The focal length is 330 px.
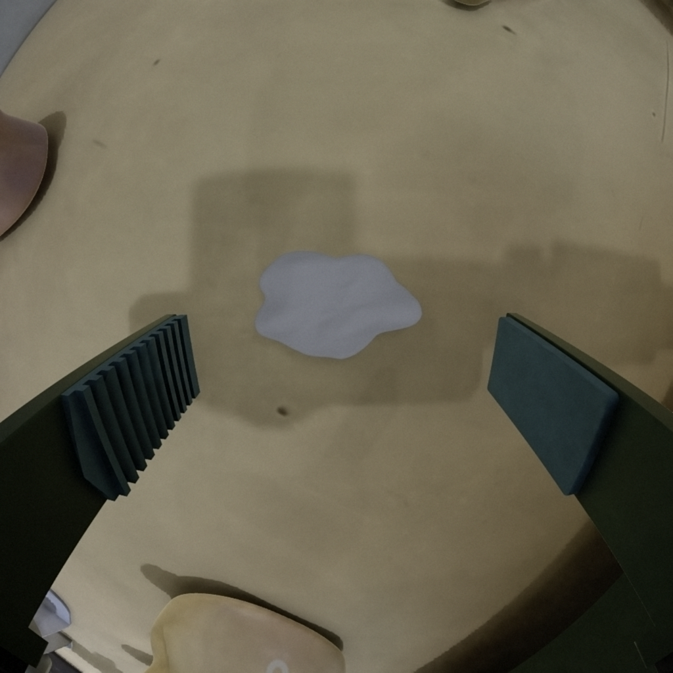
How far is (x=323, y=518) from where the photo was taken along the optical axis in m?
0.156

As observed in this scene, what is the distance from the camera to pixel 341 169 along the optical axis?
13.3 centimetres

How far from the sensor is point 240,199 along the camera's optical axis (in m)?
0.135

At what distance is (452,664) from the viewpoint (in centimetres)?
18.5

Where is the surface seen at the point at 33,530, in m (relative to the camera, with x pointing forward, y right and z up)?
(0.028, -0.045, -0.029)

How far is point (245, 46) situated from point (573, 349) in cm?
19.6

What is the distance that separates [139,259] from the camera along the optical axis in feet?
0.453

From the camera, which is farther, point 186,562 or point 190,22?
point 186,562

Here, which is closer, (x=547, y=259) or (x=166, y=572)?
(x=547, y=259)

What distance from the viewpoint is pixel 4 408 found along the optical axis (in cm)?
15.2

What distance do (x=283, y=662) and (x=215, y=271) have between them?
0.762 ft

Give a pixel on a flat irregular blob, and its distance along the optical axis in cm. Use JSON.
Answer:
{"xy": [296, 288], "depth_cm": 12.1}

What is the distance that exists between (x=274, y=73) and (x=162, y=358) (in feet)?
0.483

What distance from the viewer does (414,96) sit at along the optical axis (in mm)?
127

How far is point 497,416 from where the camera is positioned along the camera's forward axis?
0.148m

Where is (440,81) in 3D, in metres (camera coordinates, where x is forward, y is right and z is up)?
(0.125, 0.053, 0.129)

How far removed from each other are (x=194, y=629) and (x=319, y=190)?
0.247m

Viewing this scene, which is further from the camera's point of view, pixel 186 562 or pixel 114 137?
pixel 186 562
